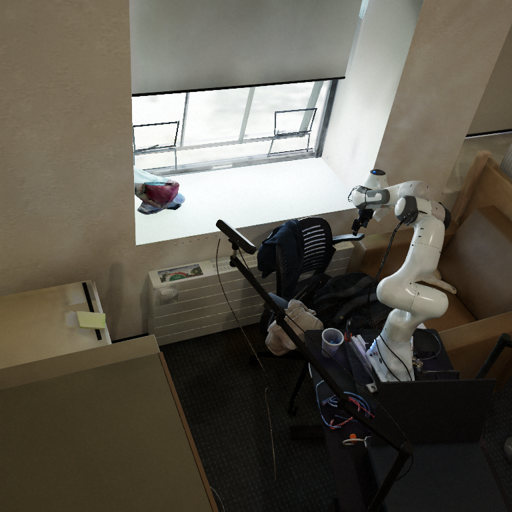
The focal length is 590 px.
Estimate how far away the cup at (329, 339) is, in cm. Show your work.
Physical span ≈ 8.1 cm
Endpoints: (322, 334), (339, 346)
Apparent span = √((339 - 322)² + (346 - 334)²) = 21 px
Distance from the camera = focal length × physical span / apparent span = 590 × 8.1 / 21 = 227.6 cm
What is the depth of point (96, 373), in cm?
212.5
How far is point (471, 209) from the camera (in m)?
3.391
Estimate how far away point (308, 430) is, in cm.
287.9
